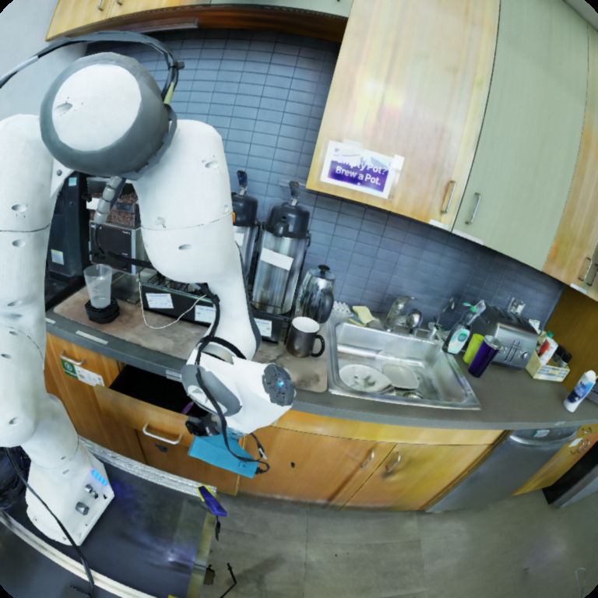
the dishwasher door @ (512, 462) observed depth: 0.864 m.
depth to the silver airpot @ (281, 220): 0.850 m.
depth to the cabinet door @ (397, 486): 0.939 m.
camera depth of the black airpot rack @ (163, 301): 0.835 m.
